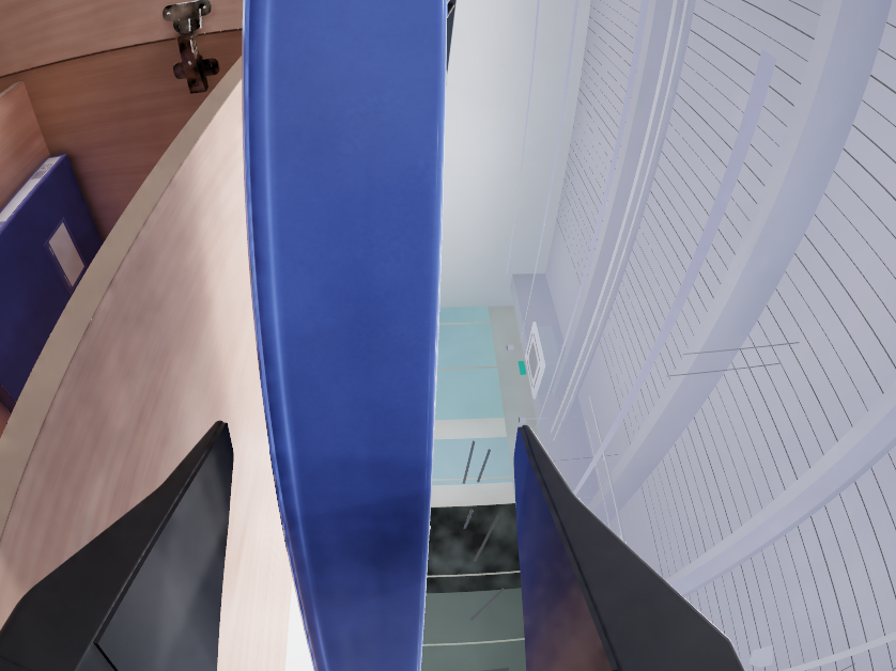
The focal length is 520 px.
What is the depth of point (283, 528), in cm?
11.3
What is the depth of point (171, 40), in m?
0.536
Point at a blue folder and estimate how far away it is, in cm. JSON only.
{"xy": [382, 0], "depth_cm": 8.1}
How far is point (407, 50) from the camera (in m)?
0.083
